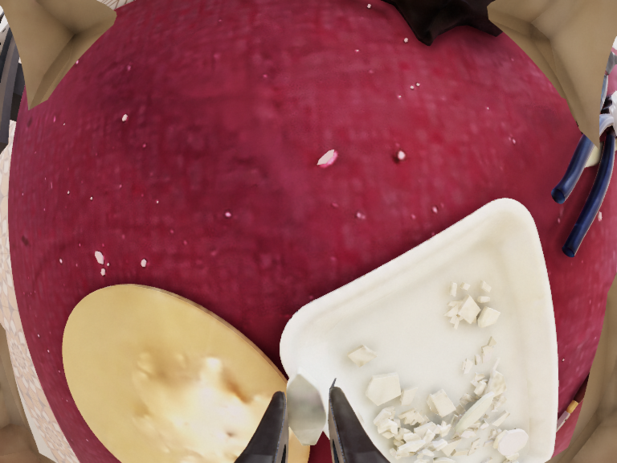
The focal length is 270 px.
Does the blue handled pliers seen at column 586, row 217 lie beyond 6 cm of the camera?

Yes

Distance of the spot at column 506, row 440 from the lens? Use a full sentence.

The depth of the spot at column 506, row 440 is 12.6 cm.

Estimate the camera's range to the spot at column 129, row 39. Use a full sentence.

From the lens, the spot at column 129, row 39 is about 13.7 cm away.

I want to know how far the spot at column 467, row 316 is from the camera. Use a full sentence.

The distance from the camera to the spot at column 467, row 316 comes out to 13.0 cm.

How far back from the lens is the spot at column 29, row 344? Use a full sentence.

In camera coordinates, the spot at column 29, row 344 has a depth of 14.8 cm.

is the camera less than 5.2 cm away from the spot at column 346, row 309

No

